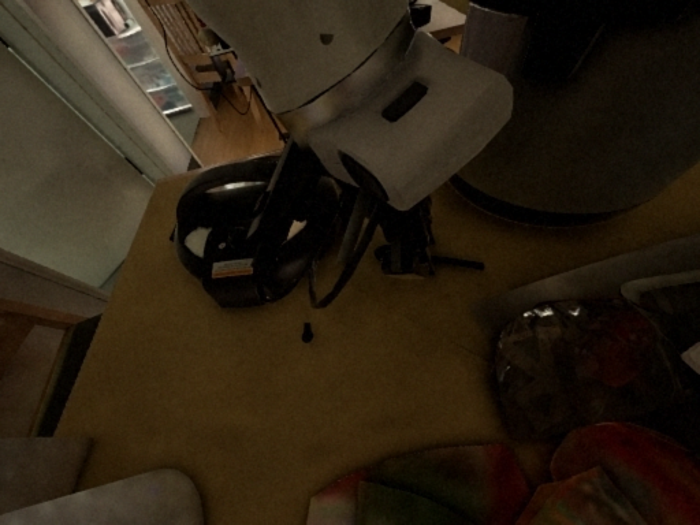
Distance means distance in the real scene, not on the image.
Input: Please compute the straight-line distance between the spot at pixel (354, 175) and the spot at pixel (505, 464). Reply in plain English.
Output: 248 mm or so.
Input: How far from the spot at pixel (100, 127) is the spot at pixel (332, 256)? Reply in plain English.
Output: Close to 1736 mm.
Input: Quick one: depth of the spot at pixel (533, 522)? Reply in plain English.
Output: 150 mm or so.
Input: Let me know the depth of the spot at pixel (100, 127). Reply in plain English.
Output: Its depth is about 1241 mm.
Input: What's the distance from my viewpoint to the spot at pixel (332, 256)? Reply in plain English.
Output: Close to 326 mm.
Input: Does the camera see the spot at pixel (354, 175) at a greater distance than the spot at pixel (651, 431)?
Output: no
